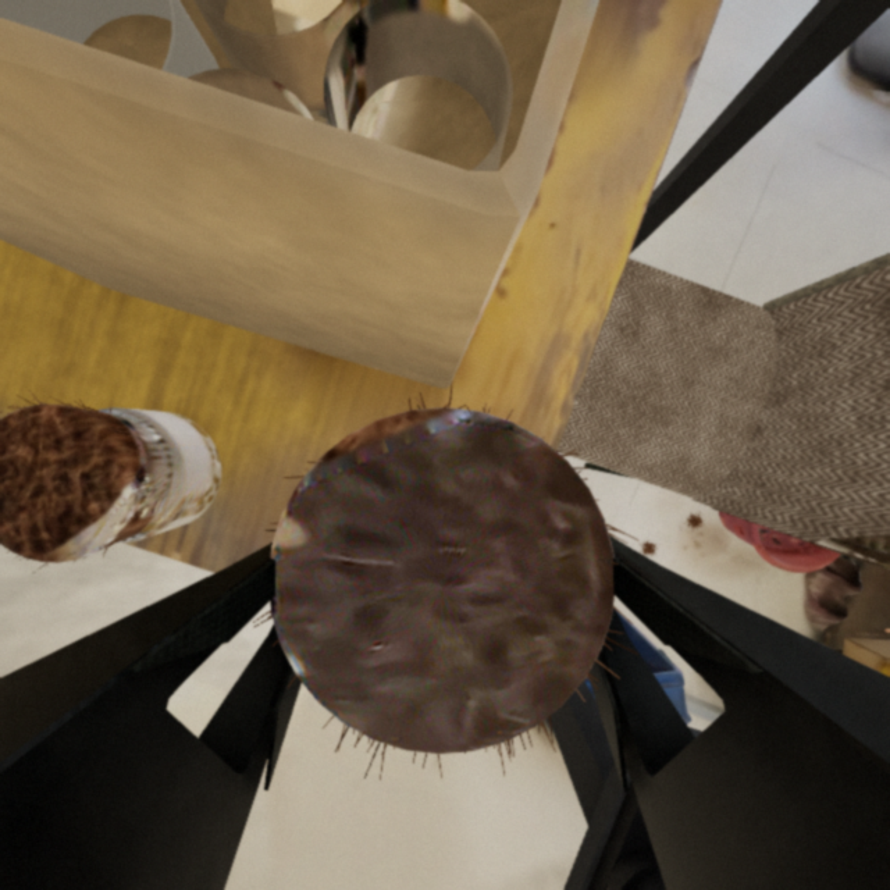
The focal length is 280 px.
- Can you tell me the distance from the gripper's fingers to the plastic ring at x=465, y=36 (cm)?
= 22.6
